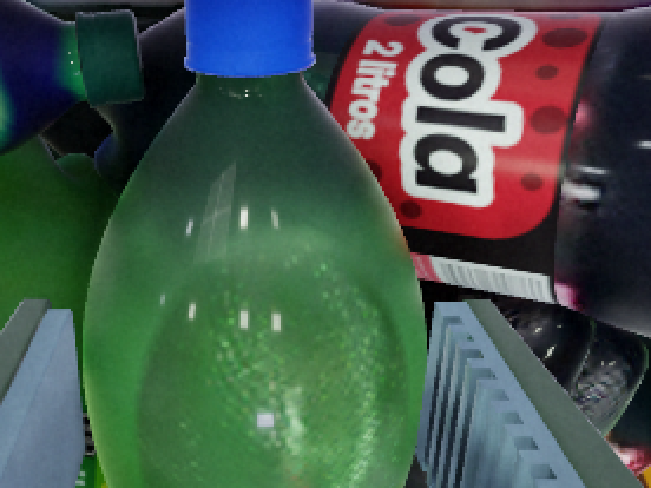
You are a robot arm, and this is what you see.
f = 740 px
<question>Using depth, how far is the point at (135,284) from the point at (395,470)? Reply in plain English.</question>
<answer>About 0.084 metres, straight-line.</answer>
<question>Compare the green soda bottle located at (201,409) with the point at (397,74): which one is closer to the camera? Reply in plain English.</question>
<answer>It's the green soda bottle located at (201,409).</answer>
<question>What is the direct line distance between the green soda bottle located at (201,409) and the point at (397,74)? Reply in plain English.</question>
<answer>About 0.117 metres.</answer>
